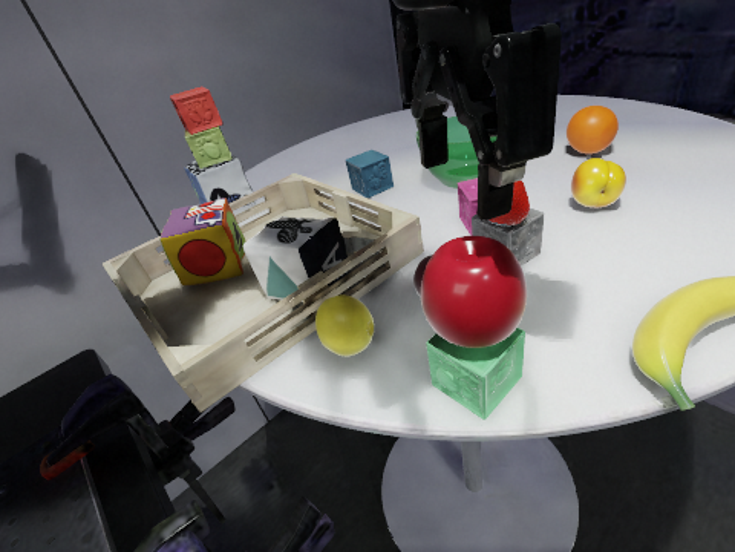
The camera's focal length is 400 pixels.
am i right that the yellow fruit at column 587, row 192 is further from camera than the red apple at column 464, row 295 yes
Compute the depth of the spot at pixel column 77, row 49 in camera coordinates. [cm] 87.0
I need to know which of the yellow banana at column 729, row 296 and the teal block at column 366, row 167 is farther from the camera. teal block
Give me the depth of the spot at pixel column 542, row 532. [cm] 112.3
